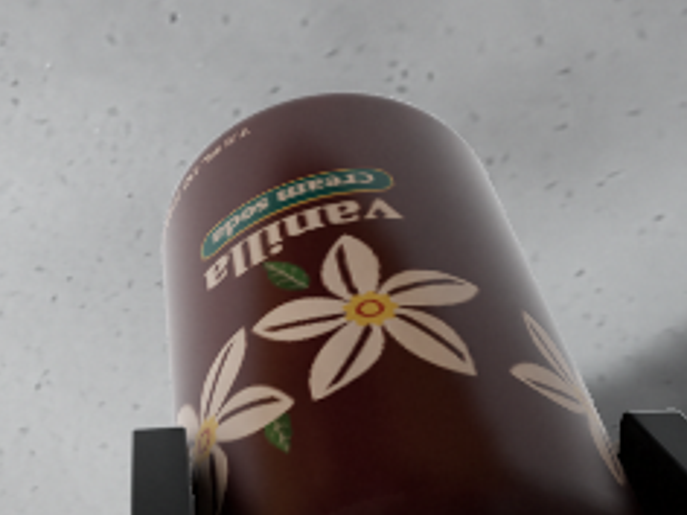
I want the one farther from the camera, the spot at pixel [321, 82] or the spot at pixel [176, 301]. The spot at pixel [321, 82].
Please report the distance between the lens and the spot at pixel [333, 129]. 19.7 centimeters.
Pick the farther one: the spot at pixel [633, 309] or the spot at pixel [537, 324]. The spot at pixel [633, 309].
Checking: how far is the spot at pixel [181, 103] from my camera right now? 35.3 centimeters.
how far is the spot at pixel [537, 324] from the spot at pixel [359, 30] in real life 19.2 centimeters.
